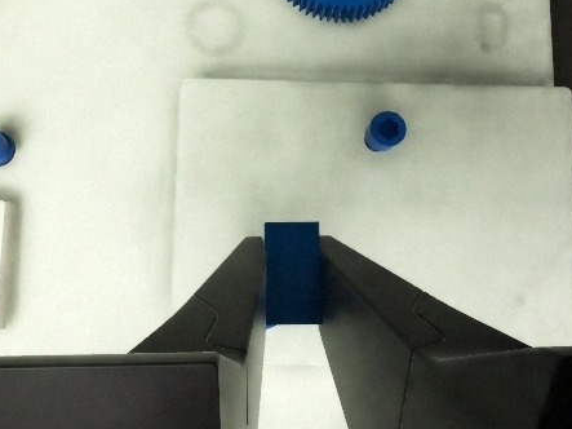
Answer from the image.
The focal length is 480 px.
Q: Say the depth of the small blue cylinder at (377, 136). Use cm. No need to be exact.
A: 17cm.
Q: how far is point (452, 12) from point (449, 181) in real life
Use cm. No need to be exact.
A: 8cm.
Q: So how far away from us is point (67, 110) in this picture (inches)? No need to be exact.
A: 7in.
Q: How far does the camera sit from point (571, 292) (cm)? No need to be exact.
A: 19cm.
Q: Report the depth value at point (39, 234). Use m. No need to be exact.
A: 0.18m.
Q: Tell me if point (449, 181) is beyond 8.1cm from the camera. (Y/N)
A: Y.
